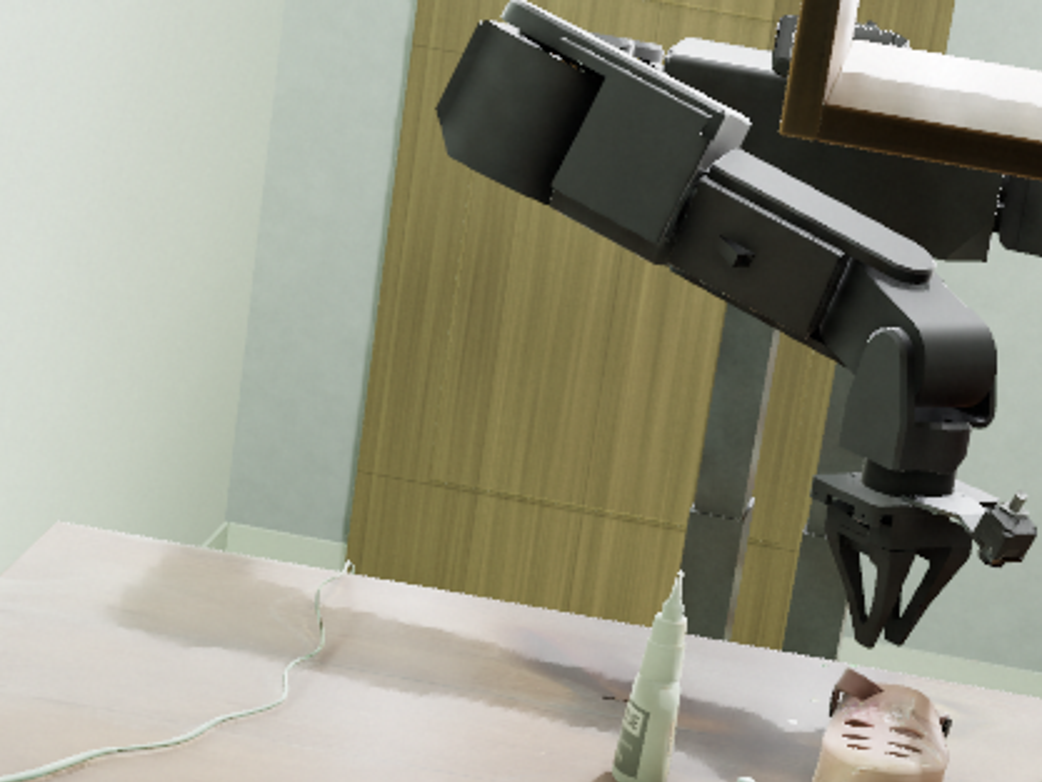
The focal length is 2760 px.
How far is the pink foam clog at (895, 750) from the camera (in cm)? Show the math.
Actual size ≈ 7.3 cm
Edge pixels: (824, 735), (946, 762)
Size in the image = √((946 - 824)² + (762 - 735)²) = 125 px
Distance = focal length · actual size / size in the image = 2760 · 7.3 / 125 = 161.2 cm
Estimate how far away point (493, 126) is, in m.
1.698
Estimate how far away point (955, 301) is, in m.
1.674
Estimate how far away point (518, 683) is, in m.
1.731
